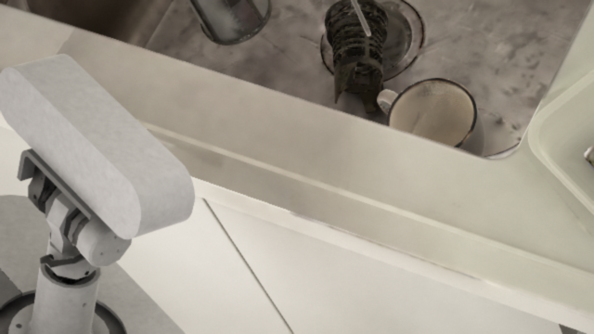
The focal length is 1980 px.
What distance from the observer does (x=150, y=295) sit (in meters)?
2.530

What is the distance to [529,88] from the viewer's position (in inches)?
82.09

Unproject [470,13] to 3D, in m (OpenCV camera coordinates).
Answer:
(0.188, -0.167, 2.153)

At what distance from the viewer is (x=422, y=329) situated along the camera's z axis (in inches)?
83.41

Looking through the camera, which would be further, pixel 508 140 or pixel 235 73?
pixel 235 73

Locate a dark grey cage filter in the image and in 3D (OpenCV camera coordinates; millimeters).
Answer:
(348, 71), at (54, -100, 2090)

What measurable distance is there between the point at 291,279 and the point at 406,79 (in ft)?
0.840

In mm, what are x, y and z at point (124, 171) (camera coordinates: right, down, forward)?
(-103, 2, 1183)

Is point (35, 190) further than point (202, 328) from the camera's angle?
No

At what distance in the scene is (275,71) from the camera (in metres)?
2.186

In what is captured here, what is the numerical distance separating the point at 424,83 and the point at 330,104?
0.146m

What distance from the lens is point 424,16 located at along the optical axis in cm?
216.7

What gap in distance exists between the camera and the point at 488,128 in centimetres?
207.5

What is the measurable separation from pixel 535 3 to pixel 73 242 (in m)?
0.998

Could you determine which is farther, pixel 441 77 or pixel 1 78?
pixel 441 77

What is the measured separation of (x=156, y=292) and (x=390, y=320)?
17.93 inches

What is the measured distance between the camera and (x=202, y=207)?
211.3 centimetres

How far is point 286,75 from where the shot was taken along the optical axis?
2180mm
